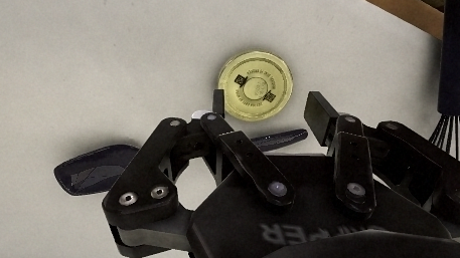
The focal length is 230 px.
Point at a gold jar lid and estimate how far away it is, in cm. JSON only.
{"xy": [253, 78], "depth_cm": 19.7}
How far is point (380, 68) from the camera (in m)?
0.205
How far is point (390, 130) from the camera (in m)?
0.115
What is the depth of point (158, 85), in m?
0.211
